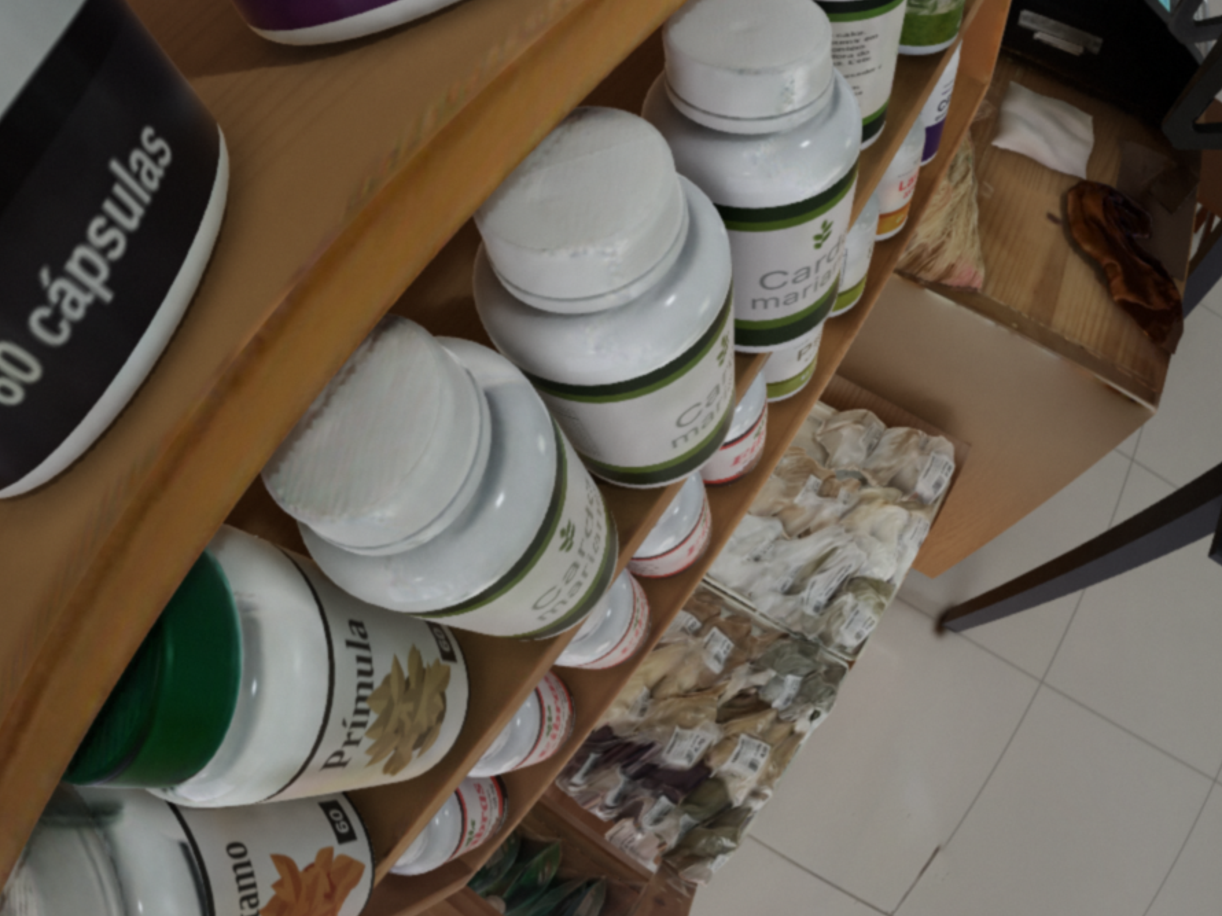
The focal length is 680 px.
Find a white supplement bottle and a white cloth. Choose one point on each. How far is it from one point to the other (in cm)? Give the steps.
White supplement bottle: pixel (438, 436), depth ~ 11.1 cm
White cloth: pixel (1031, 129), depth ~ 71.1 cm
Gap in the image plane ~ 65.3 cm
Depth gap = 71.1 - 11.1 = 60.0 cm
Straight-line distance = sqrt(gap in the image plane**2 + depth gap**2) = sqrt(65.3**2 + 60.0**2) = 88.7 cm
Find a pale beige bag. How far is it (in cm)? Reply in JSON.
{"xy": [920, 478], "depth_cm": 78.0}
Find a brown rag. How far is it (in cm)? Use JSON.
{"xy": [1088, 210], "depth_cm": 62.1}
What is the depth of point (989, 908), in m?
1.028
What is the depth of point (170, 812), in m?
0.115
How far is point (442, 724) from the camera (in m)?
0.179
